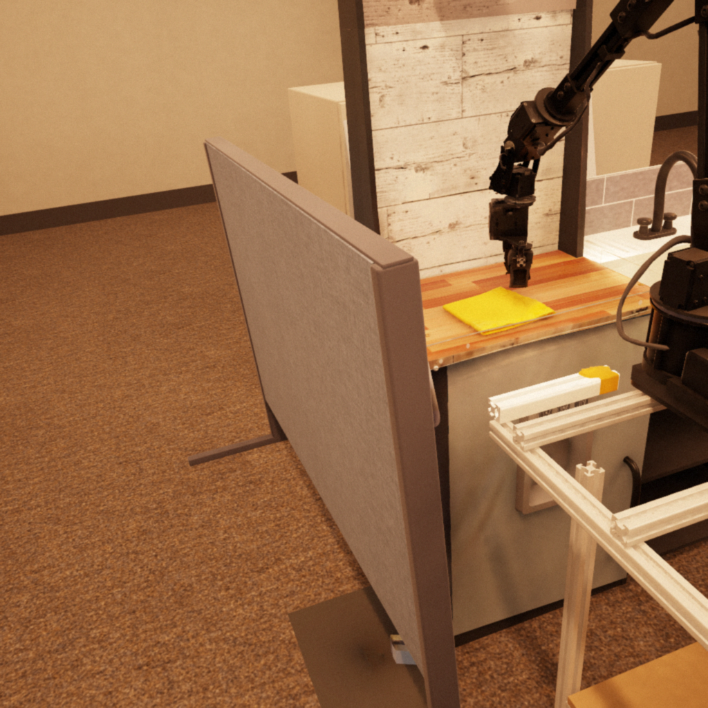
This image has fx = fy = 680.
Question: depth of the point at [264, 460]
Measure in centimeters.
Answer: 154.5 cm.

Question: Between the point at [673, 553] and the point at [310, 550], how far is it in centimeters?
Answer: 65.5 cm.

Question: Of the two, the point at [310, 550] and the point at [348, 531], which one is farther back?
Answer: The point at [310, 550].

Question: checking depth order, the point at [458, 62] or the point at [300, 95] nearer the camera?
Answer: The point at [458, 62].

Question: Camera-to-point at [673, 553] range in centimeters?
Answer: 120.0 cm.

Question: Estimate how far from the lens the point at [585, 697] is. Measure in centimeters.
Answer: 78.4 cm.

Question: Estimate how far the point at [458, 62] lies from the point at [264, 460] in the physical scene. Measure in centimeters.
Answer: 96.3 cm.

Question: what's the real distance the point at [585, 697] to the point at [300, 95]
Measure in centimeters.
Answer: 153.9 cm.

